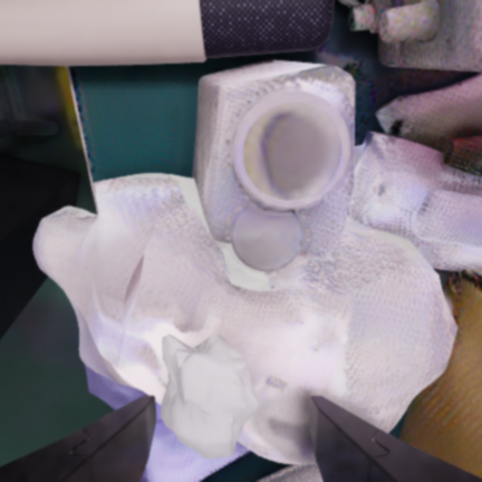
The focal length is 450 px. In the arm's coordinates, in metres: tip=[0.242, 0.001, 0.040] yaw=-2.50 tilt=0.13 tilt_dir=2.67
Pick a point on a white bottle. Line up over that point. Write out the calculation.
White bottle: pixel (270, 161)
Spot straight below the gripper: (231, 379)
Gap right in the image: about 0.014 m
Gap up in the image: about 0.078 m
Image right, in the arm's axes = (cos(yaw), sin(yaw)) = (cos(-2.50), sin(-2.50)) = (-0.801, -0.598)
Image up, in the arm's axes = (-sin(yaw), cos(yaw)) = (0.598, -0.801)
Move = gap right * image right + gap up * image up = 0.014 * (-0.801, -0.598) + 0.078 * (0.598, -0.801) = (0.035, -0.071) m
Goal = tip + move = (0.242, 0.001) + (0.035, -0.071) = (0.277, -0.070) m
Length of the move = sqrt(0.035^2 + (-0.071)^2) = 0.079 m
Already lined up (within 0.02 m)? 0.079 >= 0.02, so no
